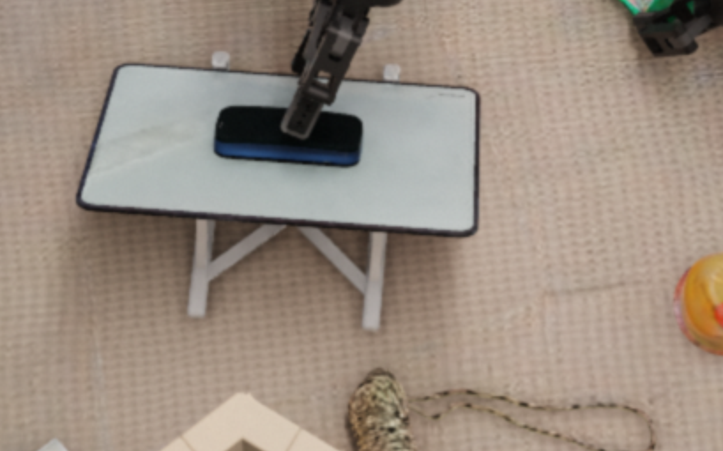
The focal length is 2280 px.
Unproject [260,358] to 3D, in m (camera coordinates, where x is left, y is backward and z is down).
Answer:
(0.080, -1.809, 0.105)

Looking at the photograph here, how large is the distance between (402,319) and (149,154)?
0.249m

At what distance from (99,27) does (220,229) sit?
0.670 ft

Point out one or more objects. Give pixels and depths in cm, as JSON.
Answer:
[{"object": "dark rounded block", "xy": [262, 140], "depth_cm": 172.4}, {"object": "folding stand", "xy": [198, 303], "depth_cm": 181.2}, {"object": "whiteboard", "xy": [421, 140], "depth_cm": 177.3}]

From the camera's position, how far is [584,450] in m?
1.790

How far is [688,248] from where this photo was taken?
1.846 metres

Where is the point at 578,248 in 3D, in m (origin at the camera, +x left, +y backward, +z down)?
(-0.176, -1.844, 0.019)

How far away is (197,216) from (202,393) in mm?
193

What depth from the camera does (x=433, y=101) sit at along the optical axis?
1.826 meters

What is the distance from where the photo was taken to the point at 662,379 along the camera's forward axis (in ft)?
5.938

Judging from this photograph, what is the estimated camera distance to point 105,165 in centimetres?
171.6

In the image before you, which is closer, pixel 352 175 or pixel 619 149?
pixel 352 175

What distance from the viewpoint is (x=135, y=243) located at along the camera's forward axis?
1.838m

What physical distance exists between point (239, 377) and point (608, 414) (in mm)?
293

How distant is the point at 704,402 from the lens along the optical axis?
5.920ft

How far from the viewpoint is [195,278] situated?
5.966 feet

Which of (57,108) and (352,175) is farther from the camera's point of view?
(57,108)
